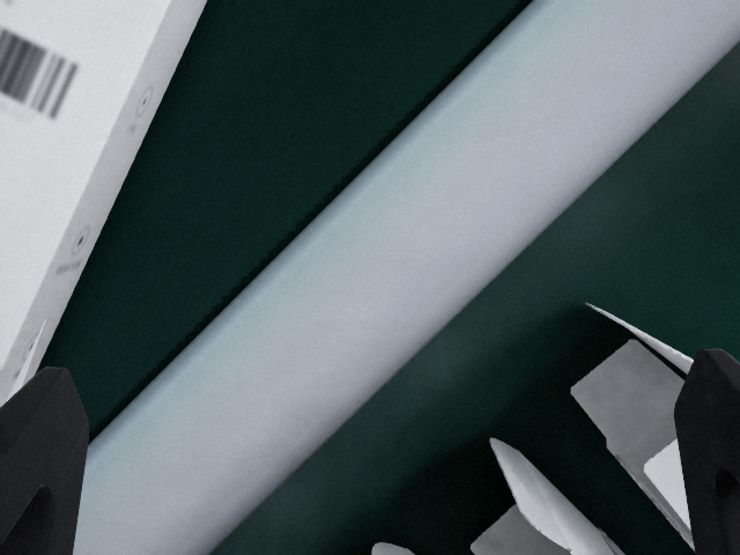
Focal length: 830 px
What's the depth of pixel [152, 431] in this frame, in cm? Leave out the unit.
21.6
Can you estimate how far pixel [568, 16] is from pixel [101, 19], in cm? Leave out the unit.
11.0
Less than 50 cm between the lens and pixel [317, 20]? Yes or no?
Yes
Where along the depth axis is pixel [101, 19], counting from the camera, in cm? Leave out the unit.
18.7
Which is at a greater distance from the camera, pixel [51, 545] or pixel [1, 178]?
pixel [1, 178]
Tell me how far it is between pixel [152, 431] and pixel [74, 454]. I need it in cm. Leave out the unit.
10.6
